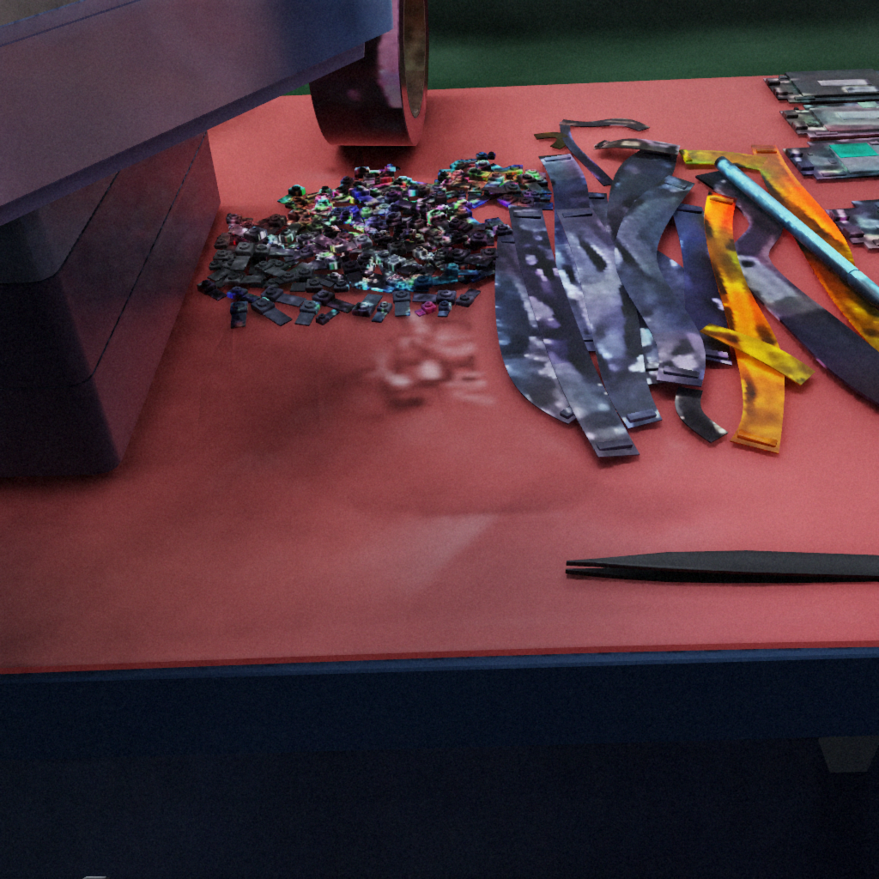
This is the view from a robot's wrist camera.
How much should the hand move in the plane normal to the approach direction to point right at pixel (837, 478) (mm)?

In the gripper's frame, pointing the fingers straight at pixel (837, 478) calls for a shift of 116 mm to the right and 34 mm down.

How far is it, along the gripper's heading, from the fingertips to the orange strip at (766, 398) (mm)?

The orange strip at (766, 398) is 263 mm ahead.

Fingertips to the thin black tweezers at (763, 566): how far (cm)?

My estimate: 20.3 cm.

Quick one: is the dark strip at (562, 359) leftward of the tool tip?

no

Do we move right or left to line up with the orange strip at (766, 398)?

I'm going with right.

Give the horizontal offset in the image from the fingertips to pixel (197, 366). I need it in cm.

Roughly 12.0 cm to the left for pixel (197, 366).

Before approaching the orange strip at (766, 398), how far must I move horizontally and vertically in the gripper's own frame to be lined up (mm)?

You'd move 101 mm to the right and 17 mm down.

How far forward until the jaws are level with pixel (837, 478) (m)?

0.227 m ahead.

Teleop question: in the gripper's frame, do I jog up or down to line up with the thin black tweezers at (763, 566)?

Move the gripper down.

